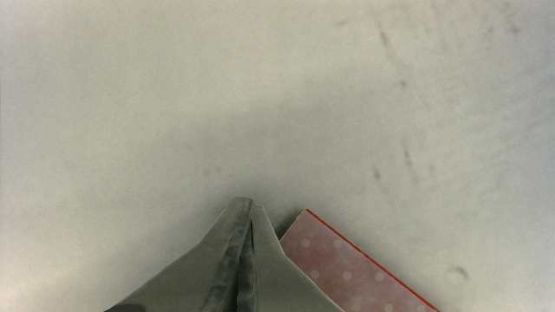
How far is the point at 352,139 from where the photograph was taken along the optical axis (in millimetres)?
155

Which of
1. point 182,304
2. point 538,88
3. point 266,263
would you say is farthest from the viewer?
point 538,88

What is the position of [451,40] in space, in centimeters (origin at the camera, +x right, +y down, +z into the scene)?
(4.8, -3.2, 15.4)

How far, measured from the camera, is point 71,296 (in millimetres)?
156

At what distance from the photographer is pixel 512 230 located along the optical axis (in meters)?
0.15

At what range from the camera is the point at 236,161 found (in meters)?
0.15

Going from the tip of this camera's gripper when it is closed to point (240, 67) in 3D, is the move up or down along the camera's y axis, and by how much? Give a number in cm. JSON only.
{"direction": "up", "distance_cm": 3.4}

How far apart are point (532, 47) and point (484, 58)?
0.01m

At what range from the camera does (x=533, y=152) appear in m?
0.15

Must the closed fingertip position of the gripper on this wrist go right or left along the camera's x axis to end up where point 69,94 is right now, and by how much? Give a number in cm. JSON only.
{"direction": "left", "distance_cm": 5.0}

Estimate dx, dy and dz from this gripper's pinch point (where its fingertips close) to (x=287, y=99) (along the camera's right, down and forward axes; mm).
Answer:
(11, -25, 11)

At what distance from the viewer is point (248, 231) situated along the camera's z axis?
0.12 m

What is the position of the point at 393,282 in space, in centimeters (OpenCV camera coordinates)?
(3.1, 3.4, 14.9)

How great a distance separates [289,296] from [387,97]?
0.08m

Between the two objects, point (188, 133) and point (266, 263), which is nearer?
point (266, 263)

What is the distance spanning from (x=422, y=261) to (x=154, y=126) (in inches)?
3.26

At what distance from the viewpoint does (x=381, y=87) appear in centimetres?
15.4

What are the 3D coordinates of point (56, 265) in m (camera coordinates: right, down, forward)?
(-0.062, 0.031, 0.156)

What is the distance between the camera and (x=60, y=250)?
156 mm

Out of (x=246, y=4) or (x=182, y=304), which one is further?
(x=246, y=4)

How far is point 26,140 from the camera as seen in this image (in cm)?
15.6

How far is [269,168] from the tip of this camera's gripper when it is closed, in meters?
0.01

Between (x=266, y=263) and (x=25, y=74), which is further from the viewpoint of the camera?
(x=25, y=74)

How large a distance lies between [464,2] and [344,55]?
0.118ft

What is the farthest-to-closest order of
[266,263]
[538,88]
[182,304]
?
[538,88]
[266,263]
[182,304]

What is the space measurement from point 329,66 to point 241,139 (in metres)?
0.03
